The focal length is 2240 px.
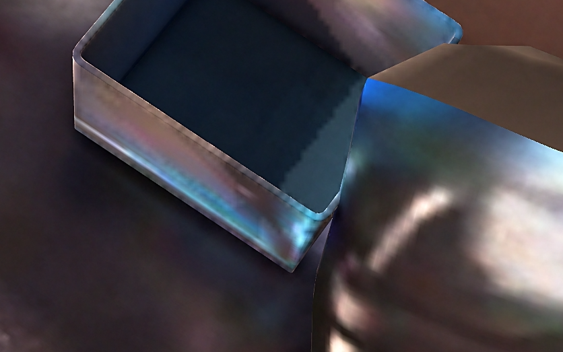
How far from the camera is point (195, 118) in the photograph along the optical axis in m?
1.647

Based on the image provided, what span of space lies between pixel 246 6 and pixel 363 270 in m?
0.276

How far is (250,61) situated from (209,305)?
19.8cm

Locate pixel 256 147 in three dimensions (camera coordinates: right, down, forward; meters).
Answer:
(-0.018, -0.021, 1.645)

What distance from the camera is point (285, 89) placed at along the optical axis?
1670 mm

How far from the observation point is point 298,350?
62.61 inches

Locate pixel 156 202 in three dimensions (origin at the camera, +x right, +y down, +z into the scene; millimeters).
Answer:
(-90, 19, 1620)

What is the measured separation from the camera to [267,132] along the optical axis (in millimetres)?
1652

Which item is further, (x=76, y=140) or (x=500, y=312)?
(x=76, y=140)

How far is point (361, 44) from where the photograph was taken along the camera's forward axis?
166.4cm

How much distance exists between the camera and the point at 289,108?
1.663m

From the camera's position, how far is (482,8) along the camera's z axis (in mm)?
1982

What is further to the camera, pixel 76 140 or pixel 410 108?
pixel 76 140

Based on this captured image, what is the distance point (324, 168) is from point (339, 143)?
2.4cm

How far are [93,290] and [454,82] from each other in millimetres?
298

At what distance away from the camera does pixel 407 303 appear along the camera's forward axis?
4.981 feet

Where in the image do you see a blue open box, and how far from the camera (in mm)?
(242, 11), 1694 mm
